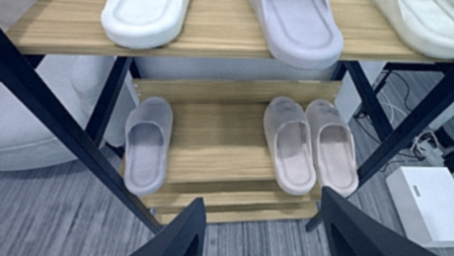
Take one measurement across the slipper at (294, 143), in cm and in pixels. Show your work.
Physical size ≈ 10.6 cm
Opposite edges: (269, 150), (310, 140)
Apparent size = sqrt((310 - 269)^2 + (150 - 140)^2) = 42 px
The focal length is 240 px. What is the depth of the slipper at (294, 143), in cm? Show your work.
Depth = focal length * physical size / apparent size = 240 * 10.6 / 42 = 60.6 cm
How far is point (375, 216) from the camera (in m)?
1.030
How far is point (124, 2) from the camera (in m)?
0.290
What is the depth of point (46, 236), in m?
0.893
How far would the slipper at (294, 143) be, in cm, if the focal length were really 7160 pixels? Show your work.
Depth = focal length * physical size / apparent size = 7160 * 10.6 / 42 = 1807.0 cm
